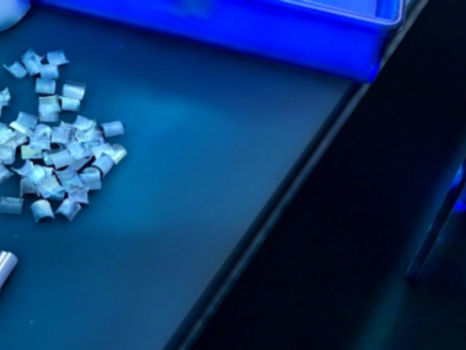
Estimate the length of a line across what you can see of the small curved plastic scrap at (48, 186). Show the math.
Actual size ≈ 1.3 cm
Edges: (39, 191), (58, 182)
Size in pixels = √((58 - 39)² + (191 - 182)²) = 21 px
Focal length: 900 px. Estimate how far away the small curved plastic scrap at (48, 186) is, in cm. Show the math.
Distance from the camera = focal length · actual size / size in pixels = 900 · 1.3 / 21 = 55.7 cm
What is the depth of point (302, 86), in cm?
65.5
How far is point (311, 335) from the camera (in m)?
1.30
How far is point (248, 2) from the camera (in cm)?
63.1
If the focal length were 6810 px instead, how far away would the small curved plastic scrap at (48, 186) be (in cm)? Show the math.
Distance from the camera = focal length · actual size / size in pixels = 6810 · 1.3 / 21 = 421.6 cm
